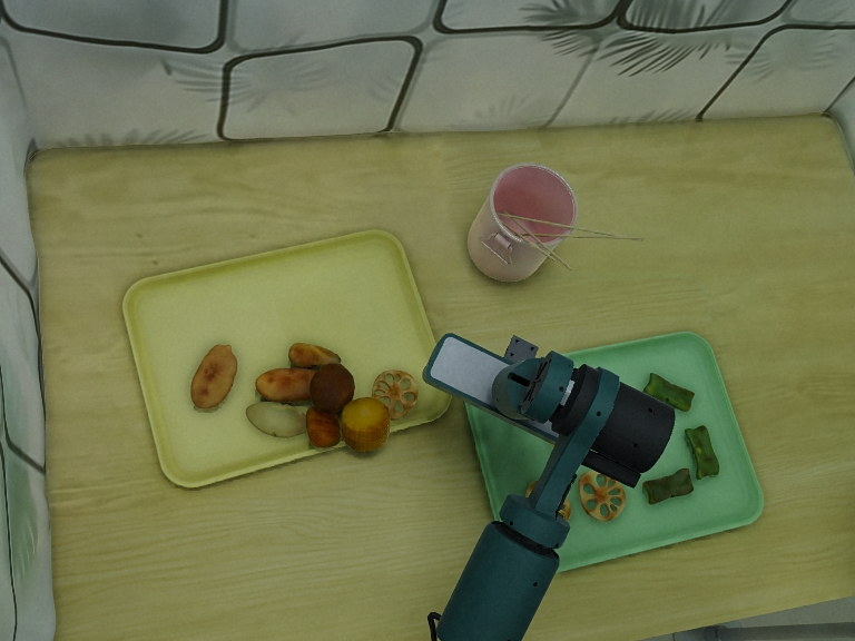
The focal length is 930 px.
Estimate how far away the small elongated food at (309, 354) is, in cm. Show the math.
Real size ≈ 5.1 cm
Edge pixels: (288, 354), (337, 354)
Size in pixels = 337 - 288 = 49 px
Depth = focal length * real size / size in pixels = 930 * 5.1 / 49 = 96.8 cm
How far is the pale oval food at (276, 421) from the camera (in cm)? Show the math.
Real size ≈ 3.6 cm
Edge pixels: (276, 402), (276, 437)
Size in pixels = 437 - 402 = 35 px
Depth = focal length * real size / size in pixels = 930 * 3.6 / 35 = 95.7 cm
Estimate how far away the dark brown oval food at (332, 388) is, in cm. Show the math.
Real size ≈ 5.1 cm
Edge pixels: (332, 362), (332, 412)
Size in pixels = 412 - 362 = 50 px
Depth = focal length * real size / size in pixels = 930 * 5.1 / 50 = 94.9 cm
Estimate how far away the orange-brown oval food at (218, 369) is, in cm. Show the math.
Real size ≈ 7.0 cm
Edge pixels: (199, 408), (230, 346)
Size in pixels = sqrt((230 - 199)^2 + (408 - 346)^2) = 69 px
Depth = focal length * real size / size in pixels = 930 * 7.0 / 69 = 94.3 cm
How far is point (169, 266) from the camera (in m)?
0.979
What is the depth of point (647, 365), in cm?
105.2
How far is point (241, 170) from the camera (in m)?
1.032
